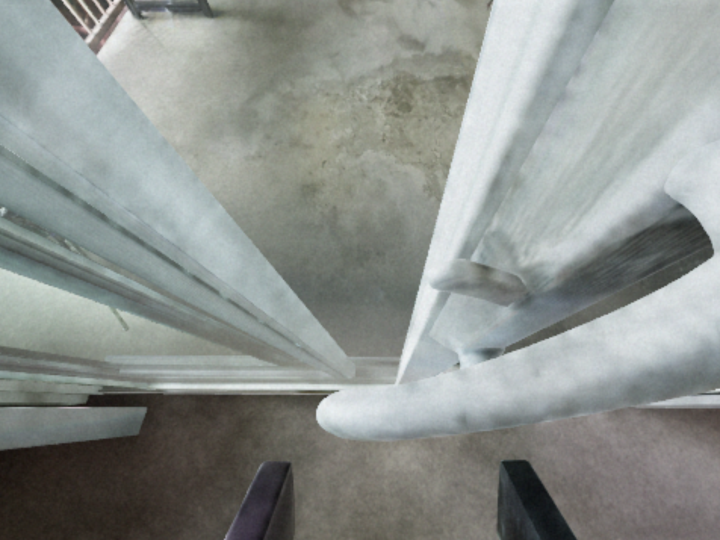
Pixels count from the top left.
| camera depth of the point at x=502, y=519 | 7.2 centimeters. |
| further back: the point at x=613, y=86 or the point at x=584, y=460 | The point at x=584, y=460. |
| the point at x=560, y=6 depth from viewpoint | 3.3 centimeters. |
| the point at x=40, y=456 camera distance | 109.0 centimeters. |
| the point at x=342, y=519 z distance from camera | 91.3 centimeters. |
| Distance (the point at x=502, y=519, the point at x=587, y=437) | 120.1 centimeters. |
